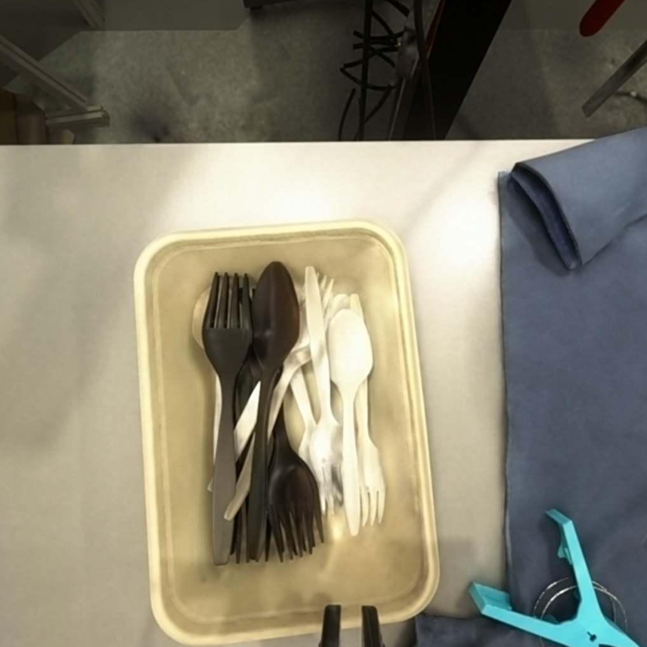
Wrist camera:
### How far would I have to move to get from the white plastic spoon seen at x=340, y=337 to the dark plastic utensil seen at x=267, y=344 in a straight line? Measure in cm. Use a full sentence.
As the crow flies, the white plastic spoon seen at x=340, y=337 to the dark plastic utensil seen at x=267, y=344 is 4.7 cm.

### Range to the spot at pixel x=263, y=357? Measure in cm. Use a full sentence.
In camera coordinates, the spot at pixel x=263, y=357 has a depth of 22.2 cm.

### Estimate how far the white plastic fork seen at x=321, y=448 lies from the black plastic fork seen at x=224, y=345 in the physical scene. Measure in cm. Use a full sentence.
The black plastic fork seen at x=224, y=345 and the white plastic fork seen at x=321, y=448 are 8.9 cm apart.

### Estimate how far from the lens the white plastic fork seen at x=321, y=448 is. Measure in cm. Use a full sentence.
The camera's distance to the white plastic fork seen at x=321, y=448 comes out to 22.1 cm.

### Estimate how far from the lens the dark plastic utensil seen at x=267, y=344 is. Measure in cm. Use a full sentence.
In this image, the depth of the dark plastic utensil seen at x=267, y=344 is roughly 22.7 cm.

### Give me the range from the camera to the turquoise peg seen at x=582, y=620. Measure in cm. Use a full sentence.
In camera coordinates, the turquoise peg seen at x=582, y=620 has a depth of 19.3 cm.

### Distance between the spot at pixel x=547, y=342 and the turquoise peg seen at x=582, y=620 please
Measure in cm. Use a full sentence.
The 3D distance between the spot at pixel x=547, y=342 and the turquoise peg seen at x=582, y=620 comes to 17.2 cm.

